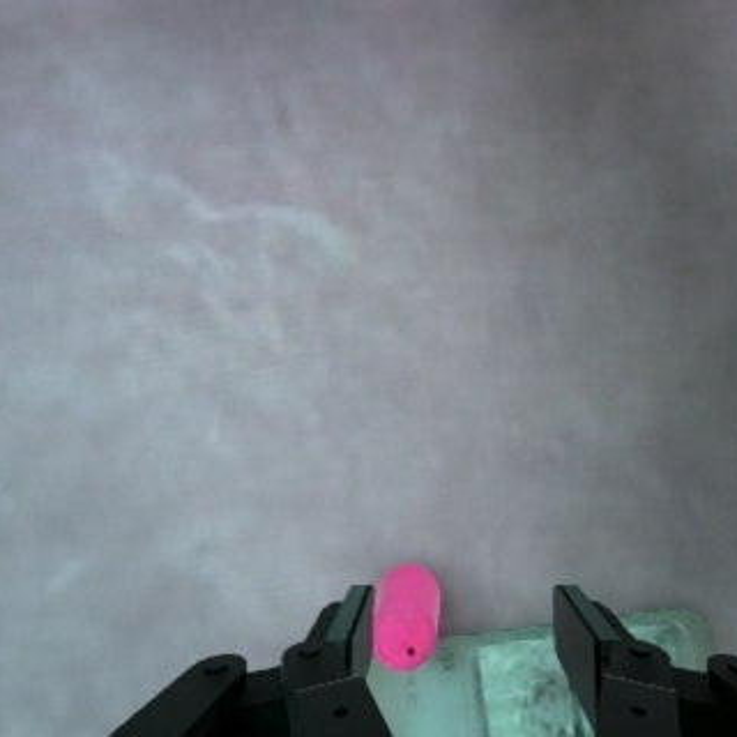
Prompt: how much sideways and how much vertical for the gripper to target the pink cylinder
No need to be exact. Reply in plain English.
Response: Needs 2 cm left and 3 cm down to point at the pink cylinder.

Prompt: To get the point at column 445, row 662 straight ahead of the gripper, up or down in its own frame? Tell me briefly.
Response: It's down in the gripper's frame.

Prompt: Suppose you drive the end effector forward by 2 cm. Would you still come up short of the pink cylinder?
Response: yep

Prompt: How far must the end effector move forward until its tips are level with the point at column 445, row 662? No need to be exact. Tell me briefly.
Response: About 8 cm.

